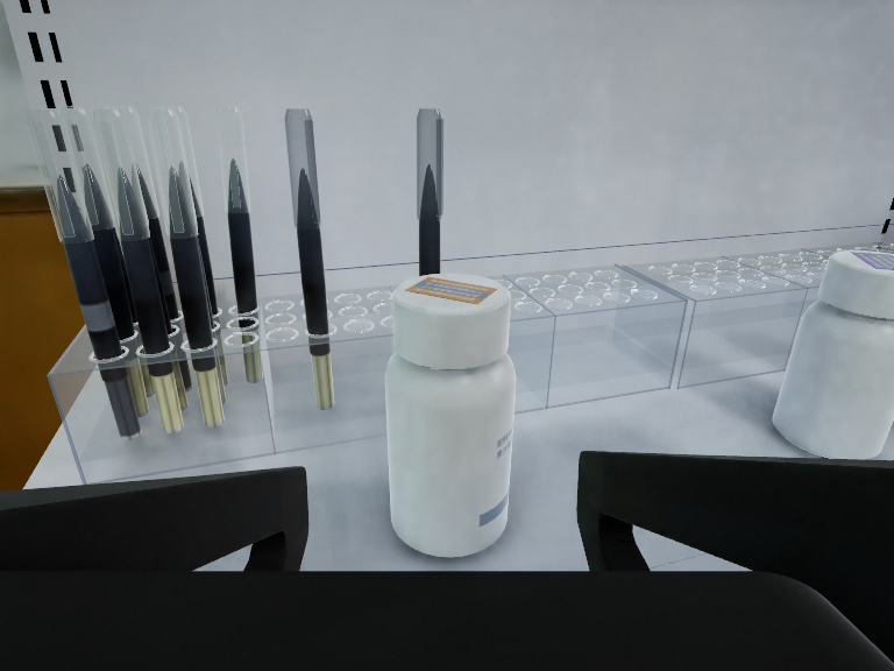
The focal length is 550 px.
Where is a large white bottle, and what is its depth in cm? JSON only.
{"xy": [446, 382], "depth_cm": 17.0}
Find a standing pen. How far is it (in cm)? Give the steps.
Pixel: (93, 282)
Opposite edges: (78, 243), (110, 358)
Size in the image = √((110 − 78)² + (358 − 243)²) = 119 px
Actual size ≈ 4.8 cm
Distance = focal length × actual size / size in the image = 550 × 4.8 / 119 = 22.2 cm
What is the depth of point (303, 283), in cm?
24.0
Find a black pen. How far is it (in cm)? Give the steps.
Pixel: (203, 334)
Opposite edges: (183, 238), (202, 348)
Size in the image = √((202 − 183)² + (348 − 238)²) = 112 px
Actual size ≈ 4.7 cm
Distance = focal length × actual size / size in the image = 550 × 4.7 / 112 = 23.1 cm
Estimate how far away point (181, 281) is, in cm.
22.1
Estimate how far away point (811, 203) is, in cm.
50.6
